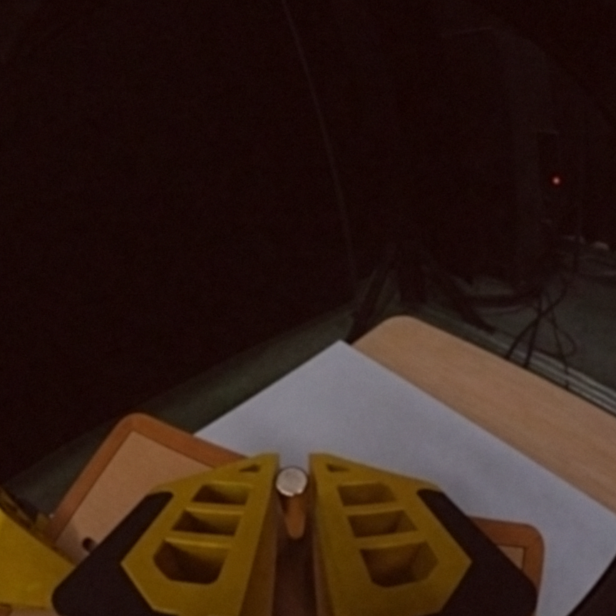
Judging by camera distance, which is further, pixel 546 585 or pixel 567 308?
pixel 567 308

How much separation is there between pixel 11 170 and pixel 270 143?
28.15 inches

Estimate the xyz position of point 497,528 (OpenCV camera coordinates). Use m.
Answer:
(0.065, 0.072, 0.085)

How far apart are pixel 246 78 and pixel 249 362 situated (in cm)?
99.8

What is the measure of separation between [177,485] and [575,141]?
6.603ft

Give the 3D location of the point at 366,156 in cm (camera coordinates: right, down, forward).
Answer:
(21.2, -53.5, 112.0)

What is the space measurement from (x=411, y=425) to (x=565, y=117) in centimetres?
185.2

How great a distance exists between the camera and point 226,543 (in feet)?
0.14

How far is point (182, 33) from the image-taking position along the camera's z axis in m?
0.64

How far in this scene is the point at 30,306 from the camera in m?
0.71

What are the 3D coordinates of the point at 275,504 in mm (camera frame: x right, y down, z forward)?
(-7, 50, 76)

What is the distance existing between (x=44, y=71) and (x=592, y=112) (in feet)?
6.80

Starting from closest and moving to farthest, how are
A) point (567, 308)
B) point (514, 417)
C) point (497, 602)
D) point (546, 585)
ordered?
point (497, 602) → point (546, 585) → point (514, 417) → point (567, 308)

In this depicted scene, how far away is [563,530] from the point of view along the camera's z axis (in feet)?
0.42

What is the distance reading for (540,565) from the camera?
7.1 centimetres

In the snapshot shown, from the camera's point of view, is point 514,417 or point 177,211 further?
point 177,211

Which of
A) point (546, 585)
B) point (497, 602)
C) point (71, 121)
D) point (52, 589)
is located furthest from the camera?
point (71, 121)

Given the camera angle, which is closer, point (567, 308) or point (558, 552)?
point (558, 552)

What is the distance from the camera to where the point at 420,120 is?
965 mm

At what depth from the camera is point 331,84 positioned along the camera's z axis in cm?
96.2

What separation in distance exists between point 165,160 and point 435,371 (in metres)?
0.82

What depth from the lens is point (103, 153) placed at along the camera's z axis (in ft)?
2.25

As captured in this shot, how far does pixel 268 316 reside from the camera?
1.14 metres
